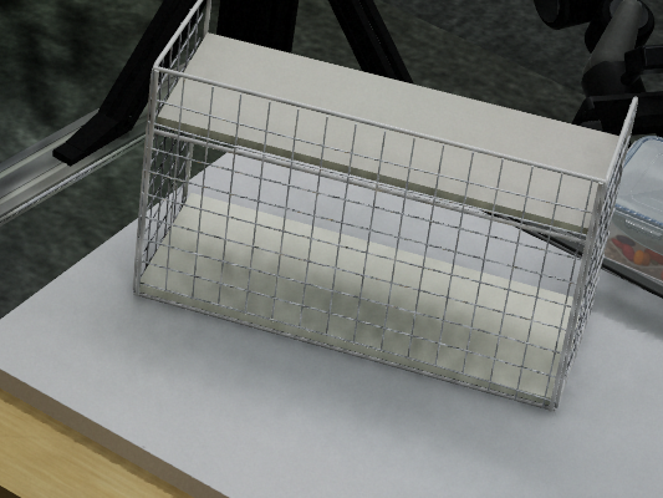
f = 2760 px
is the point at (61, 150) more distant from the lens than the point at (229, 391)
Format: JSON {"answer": true}
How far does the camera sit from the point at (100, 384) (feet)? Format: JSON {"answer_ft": 7.8}
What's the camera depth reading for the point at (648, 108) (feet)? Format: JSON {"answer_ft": 8.7}
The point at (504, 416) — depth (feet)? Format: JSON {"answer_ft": 7.9}
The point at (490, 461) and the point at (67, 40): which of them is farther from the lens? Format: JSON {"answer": "point at (67, 40)"}
